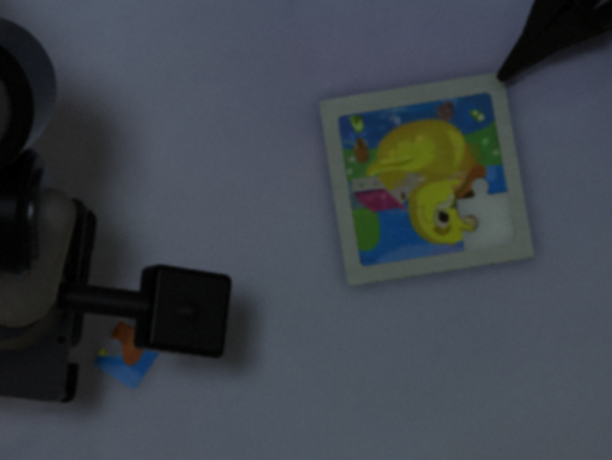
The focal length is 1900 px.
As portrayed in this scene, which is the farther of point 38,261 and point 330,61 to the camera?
point 330,61

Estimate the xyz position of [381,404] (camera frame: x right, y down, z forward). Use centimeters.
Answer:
(4.3, 9.9, 108.0)

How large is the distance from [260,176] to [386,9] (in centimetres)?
12.2

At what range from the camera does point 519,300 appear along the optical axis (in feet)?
3.562

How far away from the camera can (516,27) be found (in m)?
1.107

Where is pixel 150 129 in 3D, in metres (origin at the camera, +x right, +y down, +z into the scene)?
(-0.091, -0.059, 1.107)

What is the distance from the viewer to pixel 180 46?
1.113 meters

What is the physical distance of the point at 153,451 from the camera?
3.548ft

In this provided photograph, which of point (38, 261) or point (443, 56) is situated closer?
point (38, 261)

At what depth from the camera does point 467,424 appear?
1077mm

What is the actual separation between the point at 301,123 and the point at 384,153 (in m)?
0.052

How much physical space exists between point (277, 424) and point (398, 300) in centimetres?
9.9

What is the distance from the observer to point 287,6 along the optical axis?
1.113m

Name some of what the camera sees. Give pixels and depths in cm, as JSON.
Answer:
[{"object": "duck puzzle board", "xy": [502, 238], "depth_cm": 108.8}]

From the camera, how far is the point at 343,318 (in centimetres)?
108.8

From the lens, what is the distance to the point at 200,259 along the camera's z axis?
3.593 feet

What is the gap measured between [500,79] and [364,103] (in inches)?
3.22

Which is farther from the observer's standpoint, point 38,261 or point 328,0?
point 328,0
